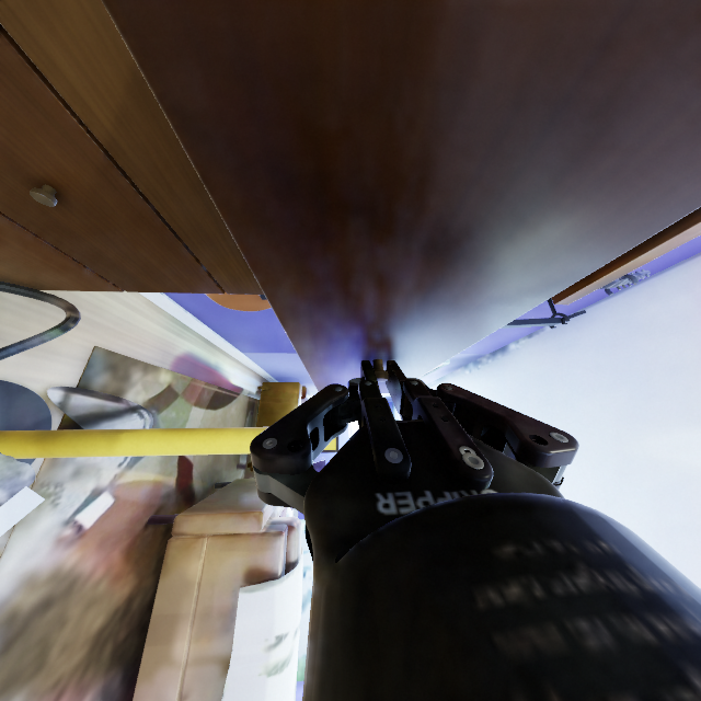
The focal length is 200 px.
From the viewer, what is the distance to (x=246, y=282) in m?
0.350

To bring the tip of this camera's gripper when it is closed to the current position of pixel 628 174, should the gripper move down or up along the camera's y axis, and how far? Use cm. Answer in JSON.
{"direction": "up", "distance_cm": 5.5}

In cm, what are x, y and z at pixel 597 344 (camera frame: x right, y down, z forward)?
(144.3, -3.5, 119.8)

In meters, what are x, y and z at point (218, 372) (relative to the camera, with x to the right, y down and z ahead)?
(-1.106, 0.188, 1.718)

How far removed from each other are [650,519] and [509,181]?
1908 mm

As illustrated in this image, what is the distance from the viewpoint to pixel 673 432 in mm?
926

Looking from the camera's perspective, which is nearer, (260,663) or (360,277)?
(360,277)

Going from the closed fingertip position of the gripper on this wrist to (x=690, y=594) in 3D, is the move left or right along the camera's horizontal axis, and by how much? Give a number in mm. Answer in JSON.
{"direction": "right", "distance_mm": 22}

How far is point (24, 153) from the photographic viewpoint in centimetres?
18.3

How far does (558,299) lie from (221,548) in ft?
5.435

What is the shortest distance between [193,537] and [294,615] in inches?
24.95

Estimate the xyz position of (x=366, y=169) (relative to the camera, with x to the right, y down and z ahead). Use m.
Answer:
(0.003, -0.037, 0.042)

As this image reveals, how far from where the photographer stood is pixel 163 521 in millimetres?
1078

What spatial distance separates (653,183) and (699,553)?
1839 millimetres

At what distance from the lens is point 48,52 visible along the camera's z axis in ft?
0.440

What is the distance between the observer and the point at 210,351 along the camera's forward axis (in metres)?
1.614

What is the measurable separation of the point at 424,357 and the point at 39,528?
1353 mm

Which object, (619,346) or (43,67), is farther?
(619,346)

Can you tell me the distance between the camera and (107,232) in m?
0.258

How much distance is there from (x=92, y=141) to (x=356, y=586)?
1.127 feet

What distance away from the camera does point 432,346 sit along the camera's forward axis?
138mm

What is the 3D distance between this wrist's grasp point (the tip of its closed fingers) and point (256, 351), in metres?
1.928

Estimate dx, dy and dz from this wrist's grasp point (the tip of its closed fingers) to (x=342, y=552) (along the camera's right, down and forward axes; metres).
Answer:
(-0.024, 0.030, -0.122)

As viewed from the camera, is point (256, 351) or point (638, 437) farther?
point (256, 351)

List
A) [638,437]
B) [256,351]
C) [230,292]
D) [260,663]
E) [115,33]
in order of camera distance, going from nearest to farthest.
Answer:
1. [115,33]
2. [230,292]
3. [260,663]
4. [638,437]
5. [256,351]

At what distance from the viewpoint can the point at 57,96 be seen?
0.154 meters

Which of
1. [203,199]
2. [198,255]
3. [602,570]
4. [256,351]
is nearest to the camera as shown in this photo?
[602,570]
